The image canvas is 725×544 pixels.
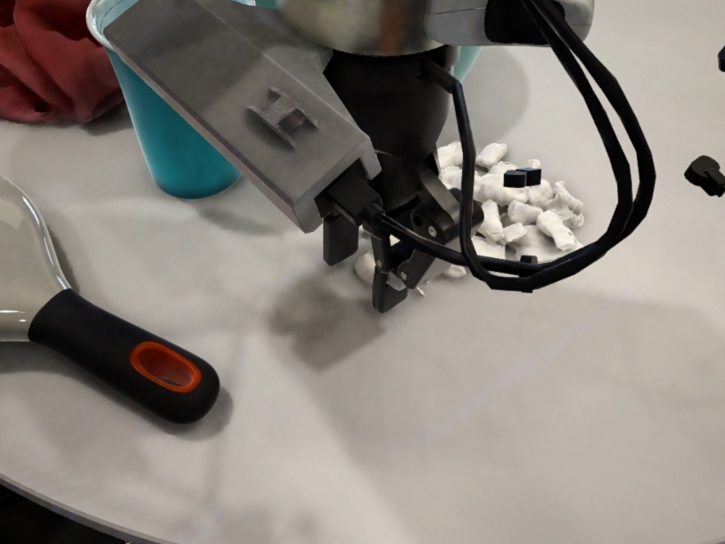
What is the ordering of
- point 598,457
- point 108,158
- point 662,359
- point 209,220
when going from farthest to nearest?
point 108,158 > point 209,220 > point 662,359 > point 598,457

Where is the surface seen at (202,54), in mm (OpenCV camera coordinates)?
(-62, -85, 349)

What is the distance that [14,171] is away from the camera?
589 millimetres

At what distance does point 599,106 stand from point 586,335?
0.279m

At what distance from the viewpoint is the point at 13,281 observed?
0.477 m

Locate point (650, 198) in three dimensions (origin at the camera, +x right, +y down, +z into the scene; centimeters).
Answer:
(8.3, -2.1, 25.9)

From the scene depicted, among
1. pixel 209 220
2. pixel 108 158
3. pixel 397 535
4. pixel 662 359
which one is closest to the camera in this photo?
pixel 397 535

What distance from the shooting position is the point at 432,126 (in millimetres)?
400

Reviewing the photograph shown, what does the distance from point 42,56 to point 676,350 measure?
17.23 inches

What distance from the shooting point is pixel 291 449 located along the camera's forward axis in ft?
1.482

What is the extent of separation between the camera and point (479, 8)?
0.343m

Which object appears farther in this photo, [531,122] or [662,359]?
[531,122]

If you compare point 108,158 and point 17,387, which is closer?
point 17,387

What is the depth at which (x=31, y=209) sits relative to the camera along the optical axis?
52.2cm

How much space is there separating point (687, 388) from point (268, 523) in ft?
0.769

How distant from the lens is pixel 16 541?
1.200 meters

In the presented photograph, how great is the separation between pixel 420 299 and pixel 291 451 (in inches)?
4.88

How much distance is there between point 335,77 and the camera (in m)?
0.373

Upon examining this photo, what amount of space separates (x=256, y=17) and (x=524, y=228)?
0.241 m

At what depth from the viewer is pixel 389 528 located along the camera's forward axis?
424 mm

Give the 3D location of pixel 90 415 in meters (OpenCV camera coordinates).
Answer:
(-0.141, 0.074, 0.463)

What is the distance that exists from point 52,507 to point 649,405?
0.309 meters

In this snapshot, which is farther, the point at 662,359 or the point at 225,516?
the point at 662,359
